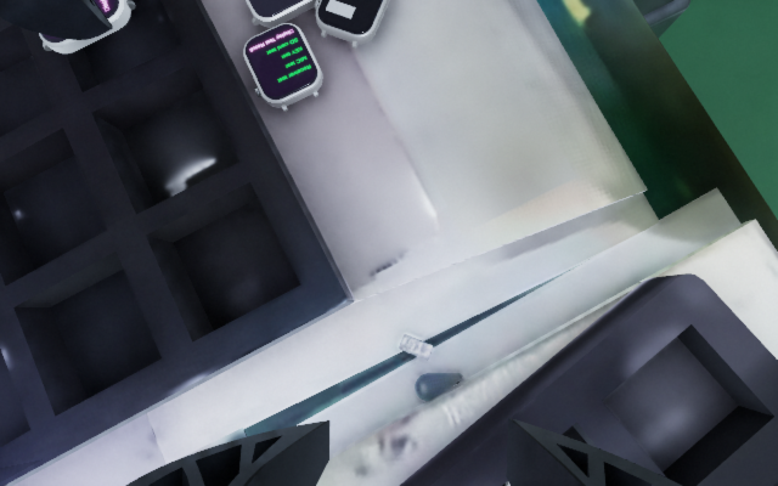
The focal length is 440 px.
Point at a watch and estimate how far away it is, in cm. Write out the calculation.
Position in the image: (282, 79)
Opposite edges: (265, 31), (297, 100)
Size in pixels = √((297 - 265)² + (100 - 31)²) = 76 px
Physical size ≈ 4.4 cm
Depth = focal length · physical size / size in pixels = 440 · 4.4 / 76 = 25.5 cm
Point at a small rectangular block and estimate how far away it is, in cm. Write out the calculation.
Position in the image: (411, 342)
Opposite edges: (401, 341), (431, 353)
Size in pixels = √((431 - 401)² + (353 - 341)²) = 32 px
Physical size ≈ 1.8 cm
Depth = focal length · physical size / size in pixels = 440 · 1.8 / 32 = 24.8 cm
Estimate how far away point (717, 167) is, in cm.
26.0
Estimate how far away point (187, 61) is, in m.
0.234
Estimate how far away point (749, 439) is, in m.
0.199
